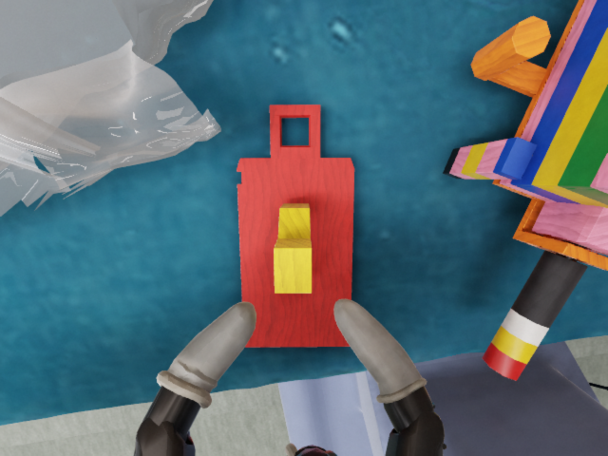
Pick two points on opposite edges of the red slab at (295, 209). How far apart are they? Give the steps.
Physical size ≈ 15.4 cm
Endpoints: (294, 104), (297, 346)
Apparent size = √((297 − 294)² + (346 − 104)²) = 242 px
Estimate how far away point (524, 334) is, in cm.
13.8
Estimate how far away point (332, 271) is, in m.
0.193
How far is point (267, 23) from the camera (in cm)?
17.2
